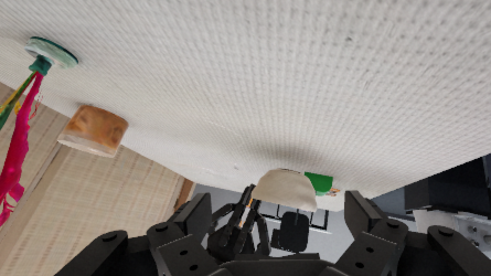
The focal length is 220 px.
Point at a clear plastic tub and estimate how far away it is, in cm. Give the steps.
Position in the image: (113, 131)
Edge pixels: (91, 141), (101, 109)
Span in the image = √((101 − 91)² + (141 − 109)²) = 34 px
Actual span ≈ 5.6 cm
Depth = focal length × actual span ÷ span in the image = 220 × 5.6 ÷ 34 = 36.2 cm
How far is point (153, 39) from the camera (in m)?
0.192
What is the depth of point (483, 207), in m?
0.551
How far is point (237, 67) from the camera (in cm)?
20.5
